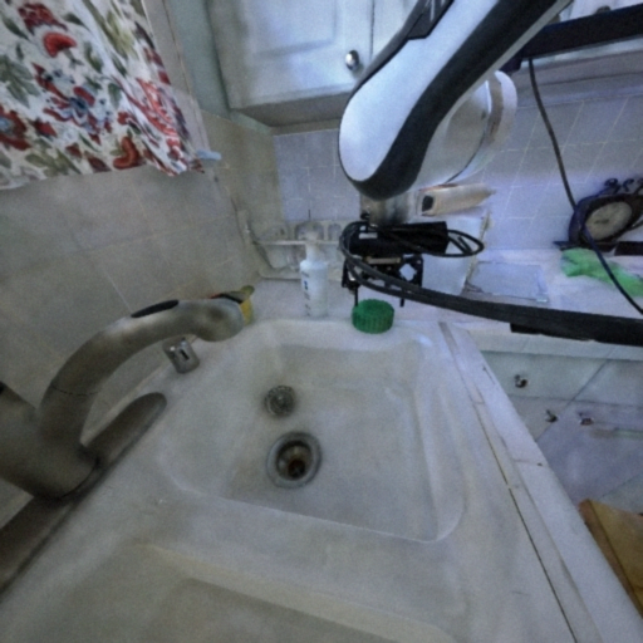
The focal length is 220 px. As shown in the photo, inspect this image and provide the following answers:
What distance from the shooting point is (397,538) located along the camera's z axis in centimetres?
23.9

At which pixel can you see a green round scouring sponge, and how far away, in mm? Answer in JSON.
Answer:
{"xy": [369, 313], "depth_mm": 488}

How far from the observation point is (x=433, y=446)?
0.376m

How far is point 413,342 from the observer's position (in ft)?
1.635

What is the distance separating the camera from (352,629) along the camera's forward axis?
27.9 cm

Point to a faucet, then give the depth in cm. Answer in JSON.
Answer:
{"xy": [48, 445], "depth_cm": 22.1}

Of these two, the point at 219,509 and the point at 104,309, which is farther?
the point at 104,309

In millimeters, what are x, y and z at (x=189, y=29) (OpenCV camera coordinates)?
(-286, -630, 470)

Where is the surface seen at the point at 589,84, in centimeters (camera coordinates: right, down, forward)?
(71.9, -63.5, 58.5)

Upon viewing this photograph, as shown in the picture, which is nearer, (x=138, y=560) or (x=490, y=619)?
(x=490, y=619)

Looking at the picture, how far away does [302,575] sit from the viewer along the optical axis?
0.219 metres

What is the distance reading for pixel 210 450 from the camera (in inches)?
16.43

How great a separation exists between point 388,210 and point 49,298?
463mm

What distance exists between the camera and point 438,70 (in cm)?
13.5

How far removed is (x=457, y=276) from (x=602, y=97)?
2.548 ft

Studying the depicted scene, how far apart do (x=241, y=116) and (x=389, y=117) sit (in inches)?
30.04

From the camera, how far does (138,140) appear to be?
0.279 meters

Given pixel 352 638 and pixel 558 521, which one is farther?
pixel 352 638

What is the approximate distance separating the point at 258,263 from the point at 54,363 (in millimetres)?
594

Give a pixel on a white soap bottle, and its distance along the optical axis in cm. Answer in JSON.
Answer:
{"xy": [317, 304], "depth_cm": 54.1}
